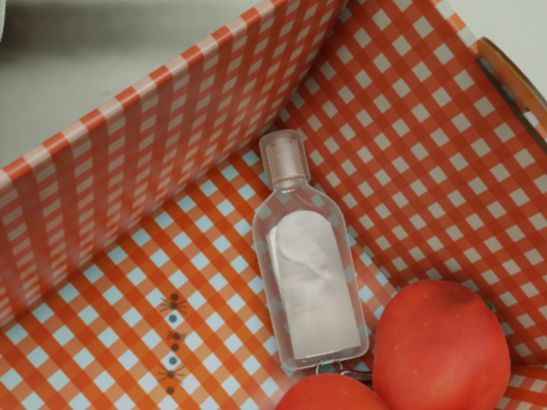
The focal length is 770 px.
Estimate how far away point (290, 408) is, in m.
0.252
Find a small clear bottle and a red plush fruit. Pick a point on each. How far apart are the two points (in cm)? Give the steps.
Small clear bottle: at (309, 255), depth ≈ 28.0 cm
Red plush fruit: at (446, 363), depth ≈ 25.0 cm
Offset in the image plane ≈ 5.7 cm
Depth offset = 28.0 - 25.0 = 3.0 cm
Distance = √(offset in the image plane² + depth offset²) = √(5.7² + 3.0²) = 6.4 cm
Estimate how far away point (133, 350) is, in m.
0.266
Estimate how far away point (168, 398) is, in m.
0.266
